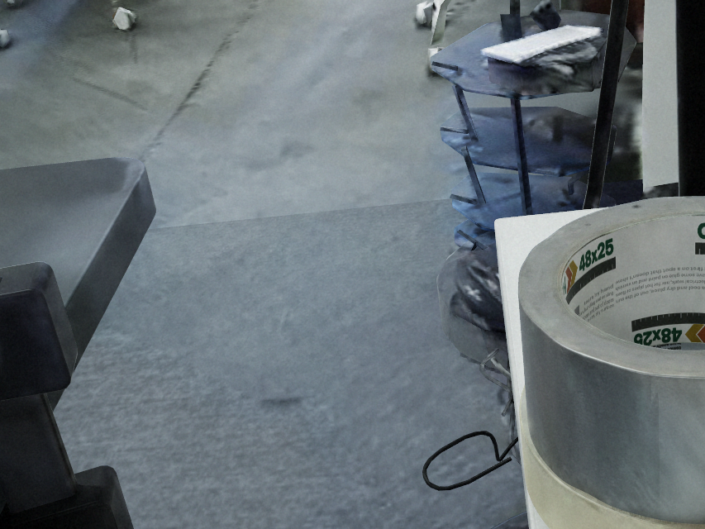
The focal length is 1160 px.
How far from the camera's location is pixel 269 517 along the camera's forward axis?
4.900ft

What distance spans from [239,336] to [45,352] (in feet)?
5.356

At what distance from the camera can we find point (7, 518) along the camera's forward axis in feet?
0.965

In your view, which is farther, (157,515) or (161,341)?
(161,341)

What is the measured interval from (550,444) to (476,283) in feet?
4.715

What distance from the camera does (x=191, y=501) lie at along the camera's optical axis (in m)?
1.545

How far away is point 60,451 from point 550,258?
156 mm

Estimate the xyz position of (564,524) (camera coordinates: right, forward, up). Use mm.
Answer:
(63, 344, -78)

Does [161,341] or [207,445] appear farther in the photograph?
[161,341]

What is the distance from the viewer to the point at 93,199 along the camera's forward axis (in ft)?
1.370

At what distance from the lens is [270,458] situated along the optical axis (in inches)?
63.05

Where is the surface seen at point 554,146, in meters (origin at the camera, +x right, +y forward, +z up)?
(0.317, 1.815, 0.185)

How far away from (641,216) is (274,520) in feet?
3.893

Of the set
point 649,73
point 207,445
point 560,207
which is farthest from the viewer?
point 560,207

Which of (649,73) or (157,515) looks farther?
(157,515)

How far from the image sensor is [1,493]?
29.4 cm

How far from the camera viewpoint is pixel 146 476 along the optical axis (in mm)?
1606

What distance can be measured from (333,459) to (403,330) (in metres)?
0.326

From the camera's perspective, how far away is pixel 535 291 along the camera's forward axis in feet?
1.107

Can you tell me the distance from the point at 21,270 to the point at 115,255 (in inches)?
4.93

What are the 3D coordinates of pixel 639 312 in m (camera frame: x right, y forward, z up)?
(0.095, 0.382, -0.016)

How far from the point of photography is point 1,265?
0.380 m

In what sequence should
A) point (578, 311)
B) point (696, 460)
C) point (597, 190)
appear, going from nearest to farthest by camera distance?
1. point (696, 460)
2. point (578, 311)
3. point (597, 190)
